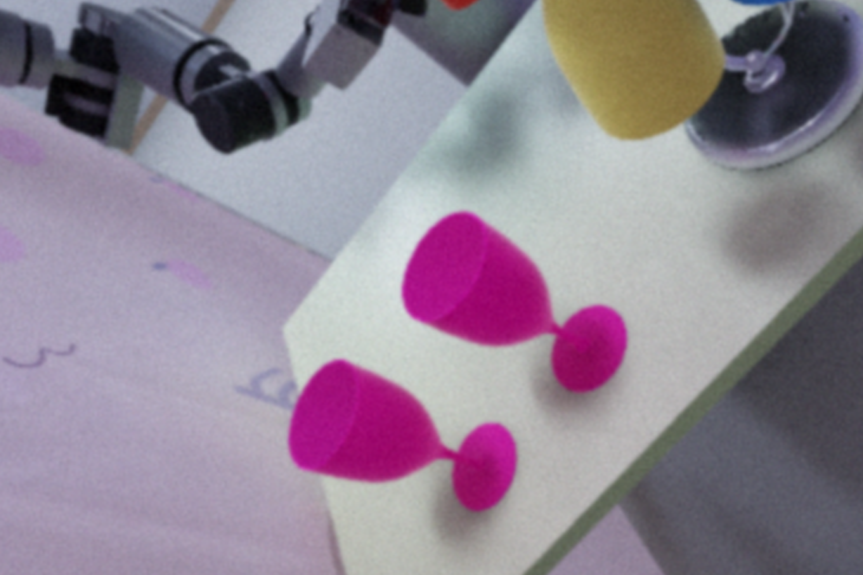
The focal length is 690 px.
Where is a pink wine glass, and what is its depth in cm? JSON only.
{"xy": [360, 415], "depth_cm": 46.6}
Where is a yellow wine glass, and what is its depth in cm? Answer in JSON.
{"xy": [630, 62], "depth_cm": 34.7}
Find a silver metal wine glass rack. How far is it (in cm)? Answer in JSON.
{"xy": [748, 126], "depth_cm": 52.8}
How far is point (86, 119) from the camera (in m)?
0.828
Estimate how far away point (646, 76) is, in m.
0.354
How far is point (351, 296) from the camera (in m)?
0.866
